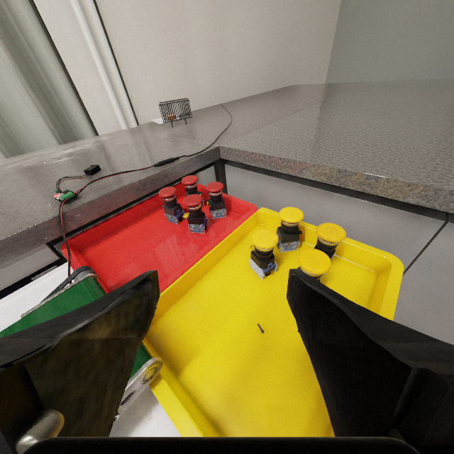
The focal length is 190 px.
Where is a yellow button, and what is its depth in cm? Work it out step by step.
Pixel: (260, 267)
Opposite edges: (250, 253), (273, 254)
Size in pixels = √((273 - 250)² + (254 - 253)²) = 23 px
True size ≈ 3.5 cm
Distance = focal length × true size / size in pixels = 190 × 3.5 / 23 = 28.9 cm
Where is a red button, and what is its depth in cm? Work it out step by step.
Pixel: (216, 198)
Opposite edges: (213, 181), (217, 218)
Size in pixels = √((217 - 213)² + (218 - 181)²) = 37 px
True size ≈ 8.1 cm
Distance = focal length × true size / size in pixels = 190 × 8.1 / 37 = 41.6 cm
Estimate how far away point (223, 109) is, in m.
1.000
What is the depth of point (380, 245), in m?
0.403
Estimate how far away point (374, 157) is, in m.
0.380
